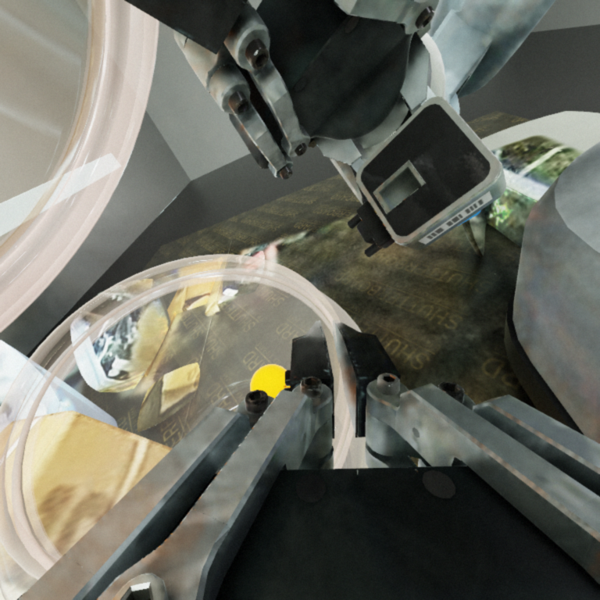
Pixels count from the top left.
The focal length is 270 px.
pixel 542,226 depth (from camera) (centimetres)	23.1
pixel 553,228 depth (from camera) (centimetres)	21.7
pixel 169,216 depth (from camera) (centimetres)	183.2
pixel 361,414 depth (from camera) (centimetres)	7.8
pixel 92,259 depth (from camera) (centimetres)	141.4
